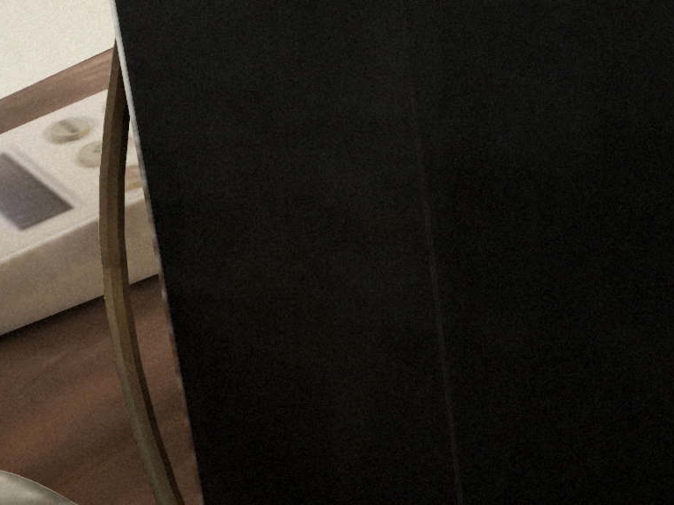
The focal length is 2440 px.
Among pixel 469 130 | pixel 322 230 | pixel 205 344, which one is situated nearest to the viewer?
pixel 469 130

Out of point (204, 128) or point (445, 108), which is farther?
point (204, 128)

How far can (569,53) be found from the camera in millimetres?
287

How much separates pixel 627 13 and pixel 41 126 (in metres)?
0.285

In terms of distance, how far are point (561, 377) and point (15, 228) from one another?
8.56 inches

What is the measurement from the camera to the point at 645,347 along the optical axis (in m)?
0.299

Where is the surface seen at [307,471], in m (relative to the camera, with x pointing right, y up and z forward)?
(-0.004, -0.033, 0.364)

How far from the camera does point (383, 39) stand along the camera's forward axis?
0.310 m

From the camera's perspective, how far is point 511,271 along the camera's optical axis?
1.021 feet

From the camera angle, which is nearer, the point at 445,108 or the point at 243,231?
the point at 445,108

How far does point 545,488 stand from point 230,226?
0.062m

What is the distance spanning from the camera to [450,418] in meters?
0.333

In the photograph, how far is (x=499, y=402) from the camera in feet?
1.064

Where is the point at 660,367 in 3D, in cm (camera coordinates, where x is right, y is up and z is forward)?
(4.0, -1.4, 29.8)

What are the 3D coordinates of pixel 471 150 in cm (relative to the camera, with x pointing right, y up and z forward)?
(1.7, 1.3, 30.7)

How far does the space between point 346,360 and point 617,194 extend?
67 mm

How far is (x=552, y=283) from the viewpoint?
306mm

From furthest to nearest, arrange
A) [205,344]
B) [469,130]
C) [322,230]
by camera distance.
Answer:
[205,344] → [322,230] → [469,130]

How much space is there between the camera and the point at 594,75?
0.285 metres

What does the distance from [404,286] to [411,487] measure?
0.034m

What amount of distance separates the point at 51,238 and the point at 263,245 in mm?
161

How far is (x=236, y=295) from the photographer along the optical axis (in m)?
0.358
